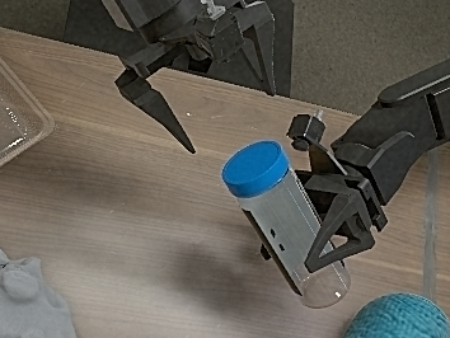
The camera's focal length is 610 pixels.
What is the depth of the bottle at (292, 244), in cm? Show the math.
Physical size ~ 5.5 cm
Edges: (271, 256), (319, 229)
Apparent size = sqrt((319 - 271)**2 + (256 - 229)**2) = 55 px
Depth = focal length * physical size / apparent size = 610 * 5.5 / 55 = 61.0 cm
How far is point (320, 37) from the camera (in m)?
2.027
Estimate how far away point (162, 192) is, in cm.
80.0
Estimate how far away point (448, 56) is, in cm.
211.6
